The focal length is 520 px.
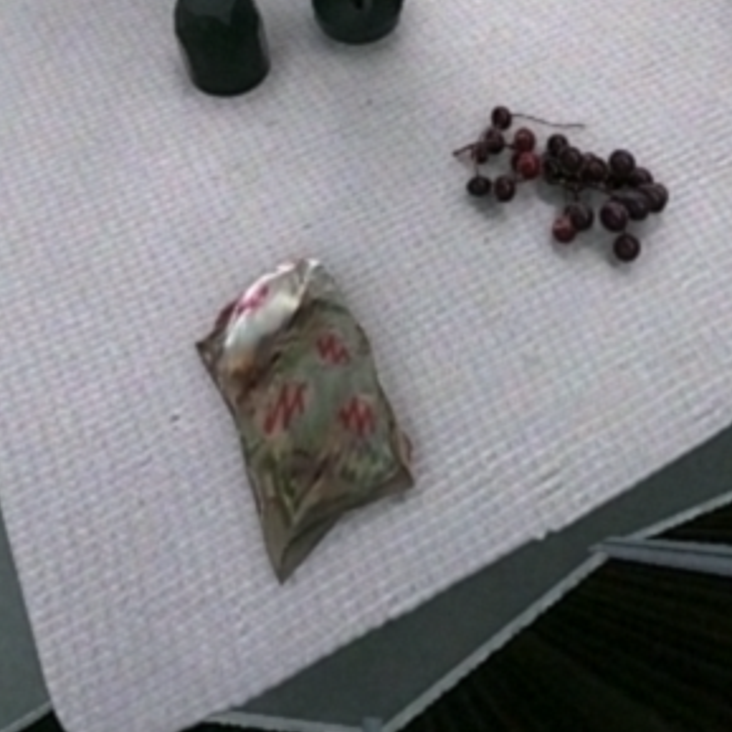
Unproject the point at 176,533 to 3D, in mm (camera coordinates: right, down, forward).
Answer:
(-122, 105, 333)

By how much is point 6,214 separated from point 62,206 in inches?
1.74

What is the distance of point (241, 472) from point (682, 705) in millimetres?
451

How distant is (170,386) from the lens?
14.08 inches

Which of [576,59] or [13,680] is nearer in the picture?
[576,59]

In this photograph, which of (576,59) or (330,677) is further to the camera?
(330,677)

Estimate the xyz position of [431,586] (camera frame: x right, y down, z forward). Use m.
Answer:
(0.038, 0.132, 0.329)

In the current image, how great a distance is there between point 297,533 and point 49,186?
33.6 cm

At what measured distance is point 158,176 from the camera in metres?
0.40

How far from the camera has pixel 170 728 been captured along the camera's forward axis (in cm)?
30.5

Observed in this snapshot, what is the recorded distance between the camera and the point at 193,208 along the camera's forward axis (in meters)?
0.40

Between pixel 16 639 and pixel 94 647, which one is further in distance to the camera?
pixel 16 639

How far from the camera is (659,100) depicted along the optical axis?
0.43m

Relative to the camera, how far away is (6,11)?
0.45m

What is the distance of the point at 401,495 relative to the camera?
0.34m

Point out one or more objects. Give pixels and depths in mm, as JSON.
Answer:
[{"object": "foil packet", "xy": [290, 401], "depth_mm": 325}, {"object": "black container", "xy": [221, 51], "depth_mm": 384}]

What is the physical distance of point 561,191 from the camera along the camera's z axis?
1.333ft

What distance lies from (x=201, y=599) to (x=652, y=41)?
1.846 feet
